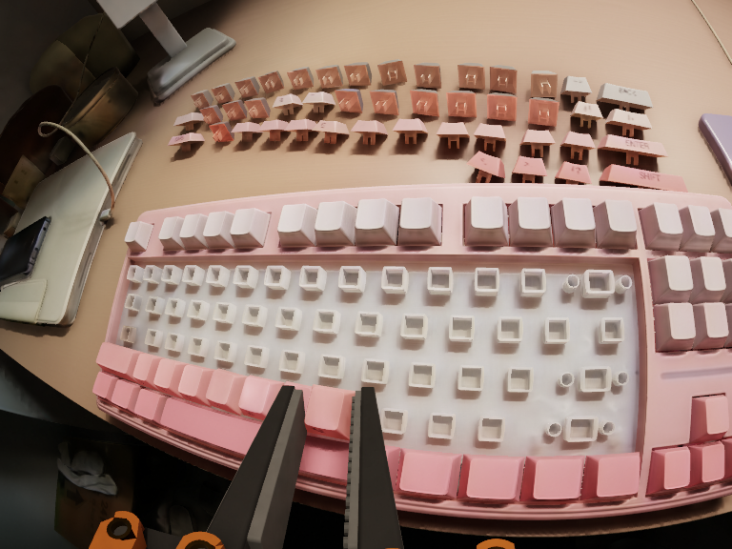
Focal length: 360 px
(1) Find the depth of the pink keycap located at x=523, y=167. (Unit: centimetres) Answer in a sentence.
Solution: The estimated depth of the pink keycap located at x=523, y=167 from the camera is 16.5 cm.
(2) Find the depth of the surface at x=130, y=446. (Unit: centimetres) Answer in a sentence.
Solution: The estimated depth of the surface at x=130, y=446 from the camera is 74.9 cm.
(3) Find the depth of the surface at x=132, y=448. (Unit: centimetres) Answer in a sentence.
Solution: The estimated depth of the surface at x=132, y=448 from the camera is 74.5 cm.
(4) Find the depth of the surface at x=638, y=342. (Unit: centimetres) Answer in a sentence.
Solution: The estimated depth of the surface at x=638, y=342 from the camera is 11.4 cm.
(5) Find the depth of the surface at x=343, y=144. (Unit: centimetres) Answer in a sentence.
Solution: The estimated depth of the surface at x=343, y=144 from the camera is 22.6 cm.
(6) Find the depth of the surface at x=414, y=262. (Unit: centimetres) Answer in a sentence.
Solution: The estimated depth of the surface at x=414, y=262 from the camera is 15.4 cm.
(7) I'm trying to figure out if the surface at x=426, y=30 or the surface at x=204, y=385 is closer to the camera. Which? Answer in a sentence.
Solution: From the camera's viewpoint, the closer of the surface at x=426, y=30 and the surface at x=204, y=385 is the surface at x=204, y=385.
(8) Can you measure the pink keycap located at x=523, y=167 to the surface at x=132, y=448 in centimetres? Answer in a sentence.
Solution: A straight line from the pink keycap located at x=523, y=167 to the surface at x=132, y=448 would be 105.8 cm long.
